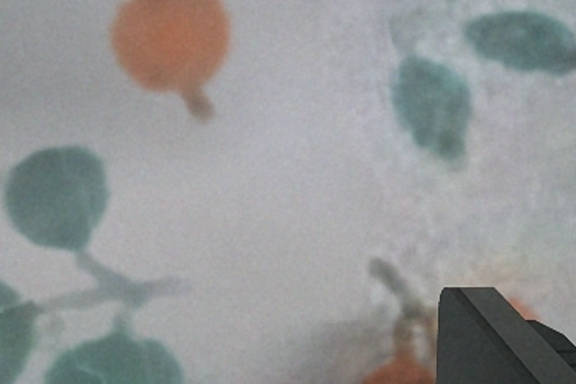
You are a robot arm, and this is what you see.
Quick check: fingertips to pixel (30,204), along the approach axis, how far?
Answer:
~7.1 cm
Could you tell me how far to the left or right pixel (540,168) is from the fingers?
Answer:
8.8 cm right
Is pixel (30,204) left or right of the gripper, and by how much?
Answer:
2.7 cm left
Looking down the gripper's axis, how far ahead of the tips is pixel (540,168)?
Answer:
~7.5 cm
